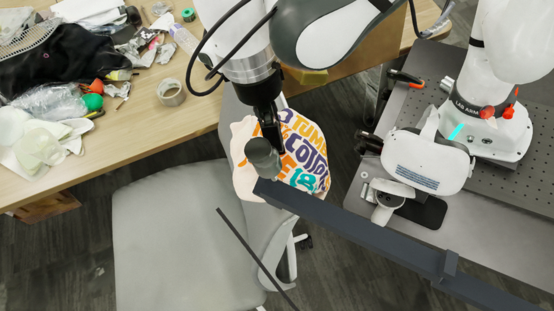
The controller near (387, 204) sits 0.9 meters from the camera.
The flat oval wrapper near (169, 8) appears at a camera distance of 1.5 meters.
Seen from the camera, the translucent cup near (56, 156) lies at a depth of 1.2 meters.
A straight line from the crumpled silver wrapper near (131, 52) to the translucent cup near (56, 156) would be 0.4 meters long.
